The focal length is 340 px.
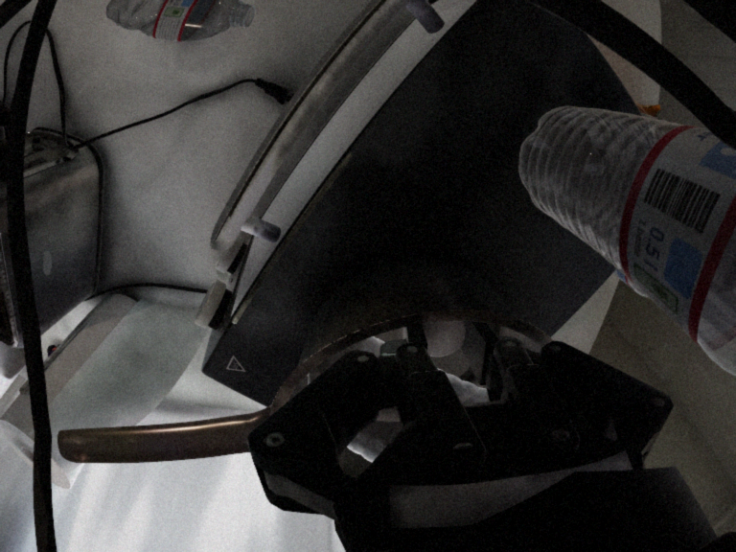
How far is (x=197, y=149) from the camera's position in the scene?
341 millimetres

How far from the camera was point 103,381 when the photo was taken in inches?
11.78

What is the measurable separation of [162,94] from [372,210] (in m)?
0.326

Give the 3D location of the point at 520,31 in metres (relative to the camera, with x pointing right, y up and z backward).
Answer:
(0.082, 0.131, -0.134)

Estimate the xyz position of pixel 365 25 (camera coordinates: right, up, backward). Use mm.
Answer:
(-1, 118, -128)

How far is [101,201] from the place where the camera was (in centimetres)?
33.8

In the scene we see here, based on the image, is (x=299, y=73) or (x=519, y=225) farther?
(x=299, y=73)

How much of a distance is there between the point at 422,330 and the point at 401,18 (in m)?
0.331

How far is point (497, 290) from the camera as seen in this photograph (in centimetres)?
20.9

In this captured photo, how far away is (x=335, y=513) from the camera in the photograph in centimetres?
6.3

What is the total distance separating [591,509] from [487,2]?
201 millimetres

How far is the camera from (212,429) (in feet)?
0.498

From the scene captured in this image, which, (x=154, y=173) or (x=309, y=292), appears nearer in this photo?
(x=309, y=292)

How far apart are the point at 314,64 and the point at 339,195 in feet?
0.750

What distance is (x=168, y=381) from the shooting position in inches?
14.43

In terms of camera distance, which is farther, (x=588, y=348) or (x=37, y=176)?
(x=588, y=348)

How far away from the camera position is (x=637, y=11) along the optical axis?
253 millimetres
